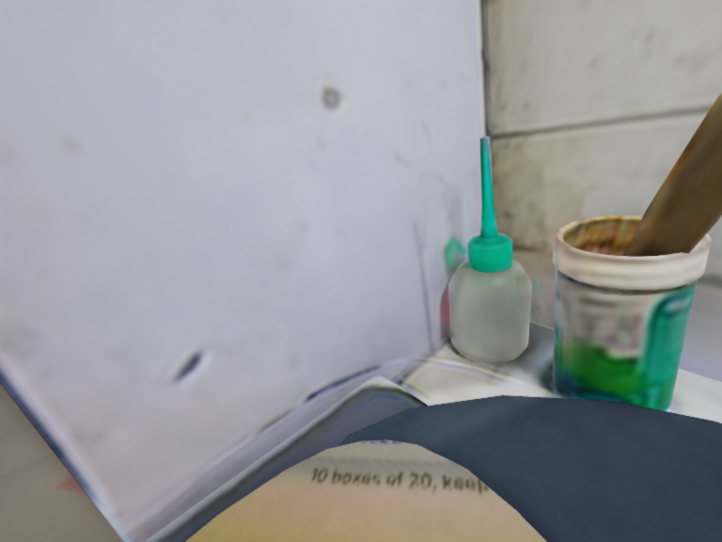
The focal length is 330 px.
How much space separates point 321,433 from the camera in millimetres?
155

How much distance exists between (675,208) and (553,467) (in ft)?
0.316

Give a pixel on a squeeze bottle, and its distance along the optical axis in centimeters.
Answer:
[502,317], 18.4 centimeters

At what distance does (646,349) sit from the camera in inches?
5.04

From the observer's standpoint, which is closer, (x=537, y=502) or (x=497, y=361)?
(x=537, y=502)

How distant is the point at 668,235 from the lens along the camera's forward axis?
110mm

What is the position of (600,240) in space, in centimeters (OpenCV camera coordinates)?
(11.3, -1.4, 15.6)

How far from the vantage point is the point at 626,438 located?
12.3 cm

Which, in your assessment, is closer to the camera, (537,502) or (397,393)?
(537,502)

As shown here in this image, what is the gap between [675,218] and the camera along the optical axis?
4.17 inches

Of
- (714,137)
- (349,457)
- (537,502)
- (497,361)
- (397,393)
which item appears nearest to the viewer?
(714,137)

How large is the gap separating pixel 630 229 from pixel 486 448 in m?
0.116

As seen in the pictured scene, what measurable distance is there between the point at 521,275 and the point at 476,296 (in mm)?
28

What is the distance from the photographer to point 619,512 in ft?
0.337

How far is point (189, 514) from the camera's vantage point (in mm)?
132

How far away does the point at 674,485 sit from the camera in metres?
0.107

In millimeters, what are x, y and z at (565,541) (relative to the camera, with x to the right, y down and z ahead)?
(61, 81, 99)

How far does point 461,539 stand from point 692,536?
0.065m
